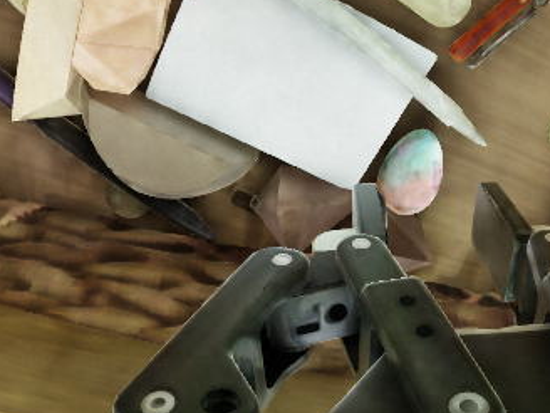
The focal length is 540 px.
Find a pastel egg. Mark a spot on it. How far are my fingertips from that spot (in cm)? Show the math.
Where the fingertips would meet: pixel (424, 210), depth ≈ 17.2 cm
Pastel egg: pixel (406, 180), depth ≈ 19.8 cm
Ahead = object depth - fingertip depth = 19.8 - 17.2 = 2.6 cm
Right of the fingertips ≈ -0.3 cm
Down from the fingertips ≈ -1.2 cm
Distance = √(ahead² + right² + down²) = √(2.6² + (-0.3)² + (-1.2)²) = 2.9 cm
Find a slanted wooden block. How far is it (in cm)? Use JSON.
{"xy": [49, 44], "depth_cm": 15.5}
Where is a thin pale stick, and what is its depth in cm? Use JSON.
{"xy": [388, 64], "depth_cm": 17.2}
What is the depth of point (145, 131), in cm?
17.3
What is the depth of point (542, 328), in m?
0.102
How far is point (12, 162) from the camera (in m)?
0.202
